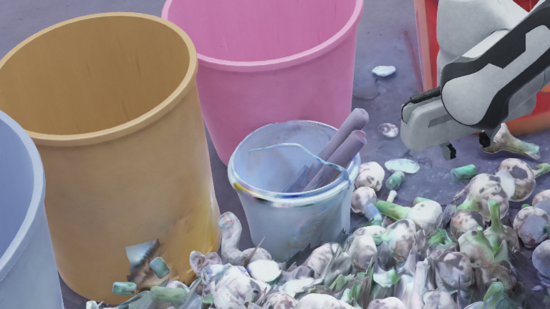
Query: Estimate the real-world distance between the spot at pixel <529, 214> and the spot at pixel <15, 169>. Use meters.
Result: 0.71 m.
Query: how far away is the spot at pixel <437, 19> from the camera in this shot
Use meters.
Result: 1.53 m.
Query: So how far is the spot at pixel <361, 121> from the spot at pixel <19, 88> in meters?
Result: 0.48 m.
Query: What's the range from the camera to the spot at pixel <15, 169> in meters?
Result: 1.32 m.
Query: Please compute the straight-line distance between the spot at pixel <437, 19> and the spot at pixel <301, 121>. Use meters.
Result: 0.27 m.
